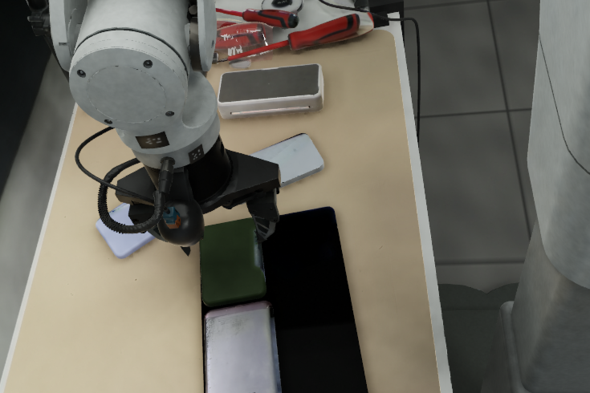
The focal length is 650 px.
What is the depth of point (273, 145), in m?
0.766
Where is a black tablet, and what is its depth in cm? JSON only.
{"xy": [320, 354], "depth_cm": 60.9}
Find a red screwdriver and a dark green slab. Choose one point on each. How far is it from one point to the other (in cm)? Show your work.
Red screwdriver: at (365, 21), depth ~ 83.1 cm
Dark green slab: at (238, 279), depth ~ 66.0 cm
Difference in the image plane ~ 35.4 cm
Depth difference = 83.1 - 66.0 = 17.1 cm
Distance = sqrt(difference in the image plane**2 + depth difference**2) = sqrt(35.4**2 + 17.1**2) = 39.3 cm
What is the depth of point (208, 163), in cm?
52.2
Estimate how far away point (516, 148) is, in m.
1.606
